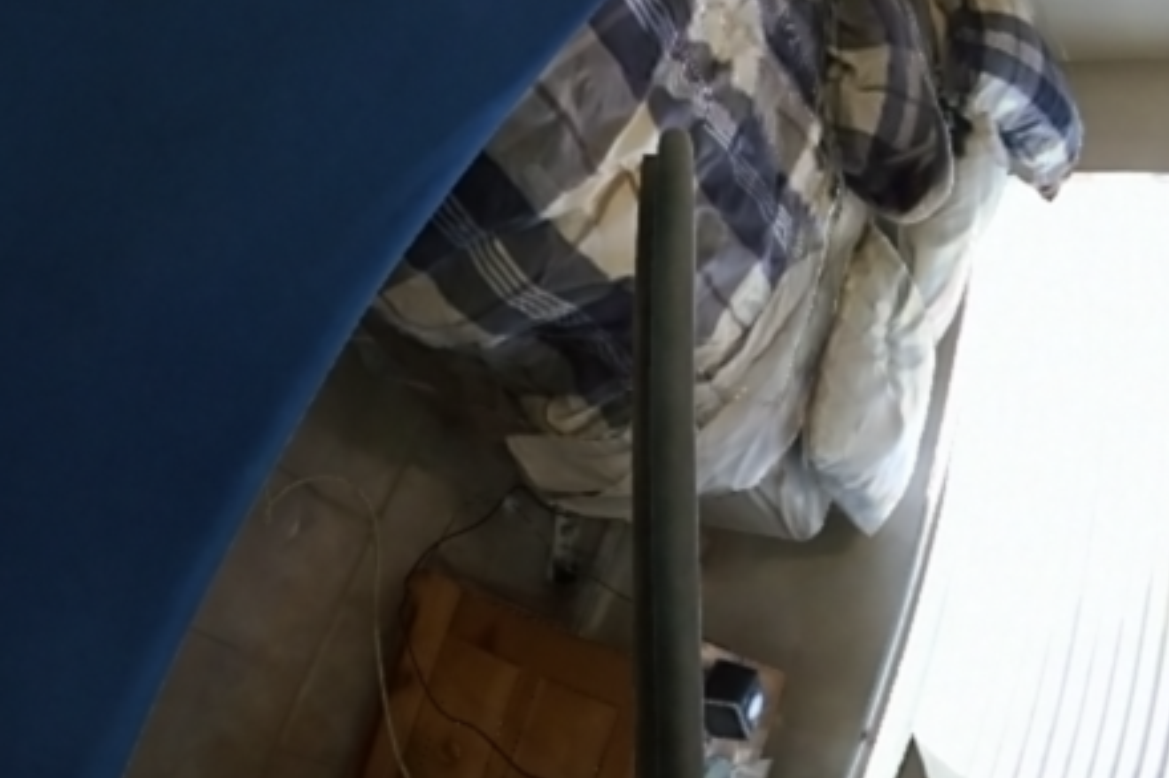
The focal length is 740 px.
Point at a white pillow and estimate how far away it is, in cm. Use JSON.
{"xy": [894, 375], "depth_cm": 110.1}
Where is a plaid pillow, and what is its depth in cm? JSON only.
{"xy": [854, 94], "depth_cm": 107.9}
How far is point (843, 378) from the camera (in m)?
1.044
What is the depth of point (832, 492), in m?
1.161
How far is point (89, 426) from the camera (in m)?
0.192
